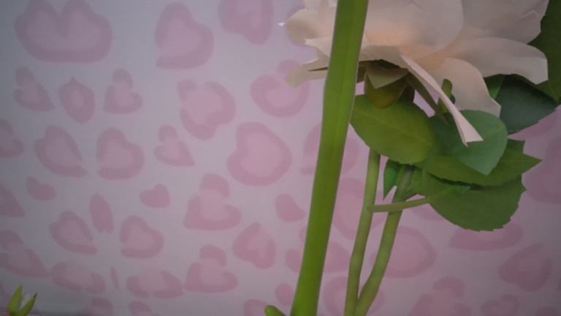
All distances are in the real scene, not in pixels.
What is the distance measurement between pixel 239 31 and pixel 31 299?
362mm

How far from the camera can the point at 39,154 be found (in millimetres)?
464

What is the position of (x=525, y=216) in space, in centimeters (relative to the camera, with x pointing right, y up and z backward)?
(25.1, -6.0, -41.2)

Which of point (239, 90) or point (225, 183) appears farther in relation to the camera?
point (225, 183)

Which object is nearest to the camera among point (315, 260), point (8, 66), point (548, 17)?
point (315, 260)

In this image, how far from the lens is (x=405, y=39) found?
0.094 metres

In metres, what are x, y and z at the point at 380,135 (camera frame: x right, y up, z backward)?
(0.027, 0.006, -0.110)

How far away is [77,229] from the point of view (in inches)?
19.72

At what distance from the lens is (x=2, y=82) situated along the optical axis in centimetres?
43.3

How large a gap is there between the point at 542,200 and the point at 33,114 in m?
0.543

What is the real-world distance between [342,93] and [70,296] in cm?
60.6

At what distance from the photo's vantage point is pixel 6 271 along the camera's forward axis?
1.793ft

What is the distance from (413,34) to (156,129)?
0.376m

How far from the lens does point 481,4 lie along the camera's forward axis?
3.26 inches

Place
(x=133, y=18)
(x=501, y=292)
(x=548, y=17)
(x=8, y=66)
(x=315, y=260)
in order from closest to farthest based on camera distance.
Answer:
(x=315, y=260) → (x=548, y=17) → (x=133, y=18) → (x=8, y=66) → (x=501, y=292)

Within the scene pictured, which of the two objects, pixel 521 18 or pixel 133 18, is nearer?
pixel 521 18

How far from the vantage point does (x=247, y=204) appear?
45.3cm

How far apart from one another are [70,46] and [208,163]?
18.2 centimetres

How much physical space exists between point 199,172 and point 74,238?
200 millimetres

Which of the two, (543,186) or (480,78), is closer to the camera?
(480,78)

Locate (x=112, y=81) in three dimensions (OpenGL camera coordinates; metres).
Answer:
(-0.174, 0.079, -0.416)

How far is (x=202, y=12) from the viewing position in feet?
1.236

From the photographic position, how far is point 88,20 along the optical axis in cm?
39.4
